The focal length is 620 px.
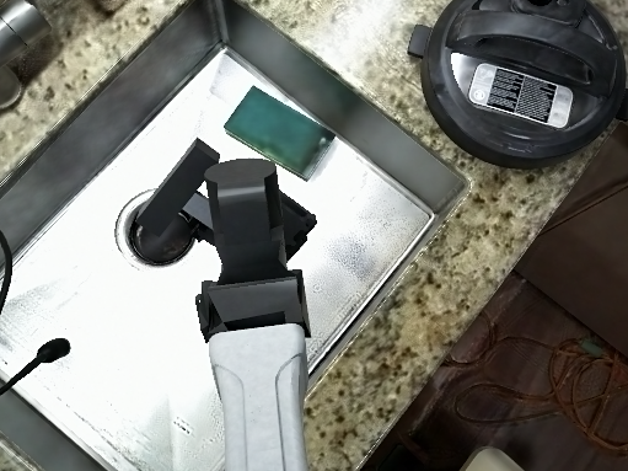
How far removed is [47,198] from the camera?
77.5 cm

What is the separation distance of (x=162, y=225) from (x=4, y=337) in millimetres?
357

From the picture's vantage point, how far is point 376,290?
2.660 feet

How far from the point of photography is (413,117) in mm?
705

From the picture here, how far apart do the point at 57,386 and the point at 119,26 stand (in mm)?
435

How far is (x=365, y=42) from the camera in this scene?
72.3cm

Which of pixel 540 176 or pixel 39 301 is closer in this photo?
pixel 540 176

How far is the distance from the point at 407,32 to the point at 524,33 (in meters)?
0.15

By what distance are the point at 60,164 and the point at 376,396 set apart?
0.46m

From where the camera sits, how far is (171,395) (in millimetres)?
776

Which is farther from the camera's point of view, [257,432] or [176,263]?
[176,263]

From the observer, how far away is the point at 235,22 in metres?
0.81

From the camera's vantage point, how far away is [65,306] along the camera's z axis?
0.80m

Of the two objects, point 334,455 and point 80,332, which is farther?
point 80,332

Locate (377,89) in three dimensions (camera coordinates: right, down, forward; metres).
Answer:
(0.073, -0.167, 0.711)

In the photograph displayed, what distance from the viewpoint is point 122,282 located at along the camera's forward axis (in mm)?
809

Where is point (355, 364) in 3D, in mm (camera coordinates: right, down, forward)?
(43, 134, 642)
